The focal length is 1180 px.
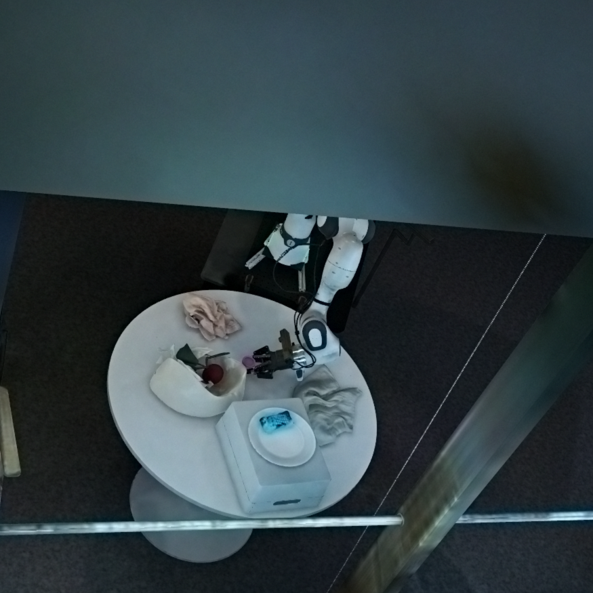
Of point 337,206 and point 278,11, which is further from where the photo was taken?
point 278,11

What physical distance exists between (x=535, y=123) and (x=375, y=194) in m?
0.602

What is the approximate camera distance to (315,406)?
14.037 feet

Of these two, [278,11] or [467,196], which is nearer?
[467,196]

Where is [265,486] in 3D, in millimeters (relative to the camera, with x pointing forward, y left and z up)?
(3808, 101, -615)

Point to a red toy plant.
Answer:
[213,377]

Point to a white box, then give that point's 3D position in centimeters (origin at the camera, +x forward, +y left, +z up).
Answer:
(256,496), at (384.0, 13.0, -65.2)

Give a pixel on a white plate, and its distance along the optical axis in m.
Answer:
(294, 438), 3.971 m

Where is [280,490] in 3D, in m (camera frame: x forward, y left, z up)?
(3.856, 0.051, -0.634)

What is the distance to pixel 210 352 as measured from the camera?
4.322 m

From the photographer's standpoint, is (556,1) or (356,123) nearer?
(356,123)

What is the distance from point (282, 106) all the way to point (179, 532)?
2451 mm

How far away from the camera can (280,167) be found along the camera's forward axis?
2.495 m

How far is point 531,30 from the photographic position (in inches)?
126.30

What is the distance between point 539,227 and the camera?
104.31 inches

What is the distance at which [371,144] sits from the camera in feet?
8.695

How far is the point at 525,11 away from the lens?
128.52 inches

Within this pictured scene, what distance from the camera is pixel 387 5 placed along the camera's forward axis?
305.4 centimetres

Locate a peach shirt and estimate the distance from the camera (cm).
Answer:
[206, 314], 437.3 cm

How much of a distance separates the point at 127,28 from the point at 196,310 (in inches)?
72.92

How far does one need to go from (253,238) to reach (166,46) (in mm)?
2230
